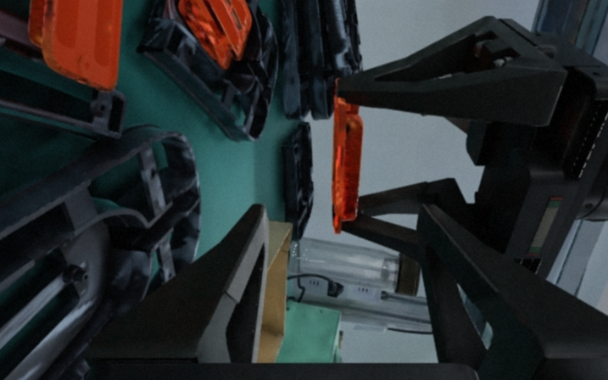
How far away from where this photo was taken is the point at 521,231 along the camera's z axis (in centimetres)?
17.2

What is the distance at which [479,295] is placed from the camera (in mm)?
99

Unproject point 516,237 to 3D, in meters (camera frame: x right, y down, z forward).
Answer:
(0.091, 0.020, 0.174)

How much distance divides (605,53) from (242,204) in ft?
1.117

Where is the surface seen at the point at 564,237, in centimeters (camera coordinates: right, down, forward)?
(11.3, 2.0, 17.5)

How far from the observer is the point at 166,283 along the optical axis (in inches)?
3.81

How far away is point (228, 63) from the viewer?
28.0 cm

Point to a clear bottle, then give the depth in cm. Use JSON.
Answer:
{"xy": [363, 273], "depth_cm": 61.5}

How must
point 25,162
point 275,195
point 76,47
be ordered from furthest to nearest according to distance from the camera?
point 275,195
point 25,162
point 76,47

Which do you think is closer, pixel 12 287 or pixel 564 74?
pixel 564 74

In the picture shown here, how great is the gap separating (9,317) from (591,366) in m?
0.179

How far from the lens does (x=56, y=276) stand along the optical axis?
174mm

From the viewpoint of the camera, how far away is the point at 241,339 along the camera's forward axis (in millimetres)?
130

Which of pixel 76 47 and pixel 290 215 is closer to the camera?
pixel 76 47

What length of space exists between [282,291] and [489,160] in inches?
13.63

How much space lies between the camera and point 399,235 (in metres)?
0.197

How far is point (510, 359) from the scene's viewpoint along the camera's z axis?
8.7cm

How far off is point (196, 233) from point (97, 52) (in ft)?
0.431
